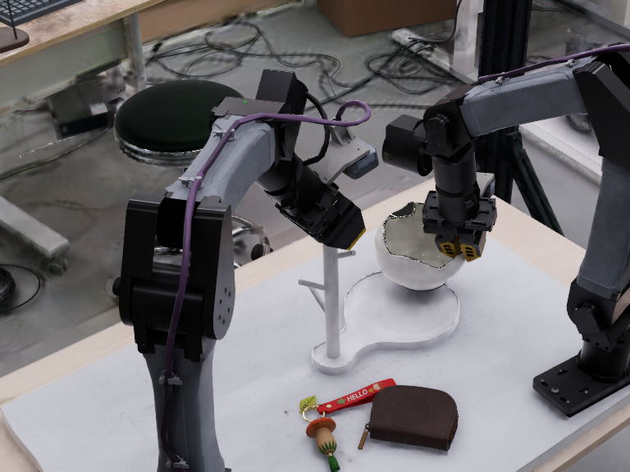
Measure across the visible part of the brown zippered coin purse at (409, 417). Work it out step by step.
True span: about 11.3 cm
Edge pixels: (370, 417), (458, 418)
Apparent span = sqrt((458 - 370)^2 + (418 - 417)^2) = 88 px
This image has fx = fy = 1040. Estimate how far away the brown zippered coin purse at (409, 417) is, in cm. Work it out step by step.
Distance from the camera = focal length * true span / apparent span = 1040 * 11.3 / 88 = 133.5 cm
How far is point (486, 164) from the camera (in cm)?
261.6
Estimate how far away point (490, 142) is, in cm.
256.4
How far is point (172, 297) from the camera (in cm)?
92.7
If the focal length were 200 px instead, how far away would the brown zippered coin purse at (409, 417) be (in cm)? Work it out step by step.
Distance from the camera = focal length * true span / apparent span = 200 * 11.3 / 88 = 25.7 cm
